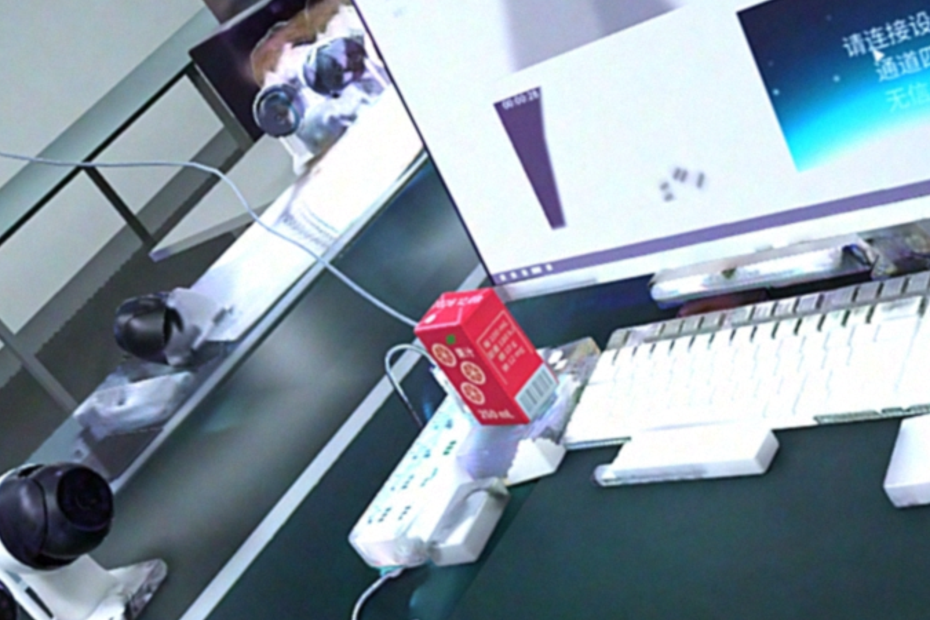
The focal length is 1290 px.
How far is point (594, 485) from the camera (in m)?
1.018
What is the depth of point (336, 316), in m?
1.746
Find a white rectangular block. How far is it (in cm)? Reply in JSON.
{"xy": [758, 449], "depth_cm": 89.6}
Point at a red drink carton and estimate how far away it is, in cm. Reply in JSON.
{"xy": [513, 394], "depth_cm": 106.5}
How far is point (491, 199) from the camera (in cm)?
103.1
